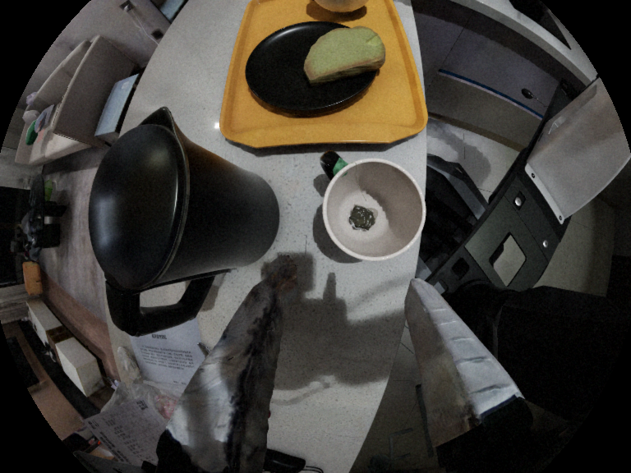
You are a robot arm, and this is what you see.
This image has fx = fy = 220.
(1) Do I correct left or right to get aligned with the black plate @ (283, 71)? Return JSON.
Solution: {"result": "left"}
(2) Gripper needs to face the green bread slice @ (364, 56). What's the shift across and up/down, in metres? Return JSON. Count right and up as positive.
Solution: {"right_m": 0.058, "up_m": 0.165}
(3) how far do the fingers have to go forward to get to the black plate @ (283, 71)
I need it in metres. Return JSON.
Solution: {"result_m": 0.295}
(4) gripper pushed 0.5 m where it points... still short of the green bread slice @ (364, 56)? Return JSON.
Solution: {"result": false}
(5) Ignoring left-right and up-down, how far ahead of the fingers along the tool axis is the black kettle @ (206, 203), in metres? Return JSON.
Solution: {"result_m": 0.060}
(6) From the tips of the fingers, how far is it to the mug @ (381, 213), in metres? Return JSON.
Solution: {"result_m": 0.202}
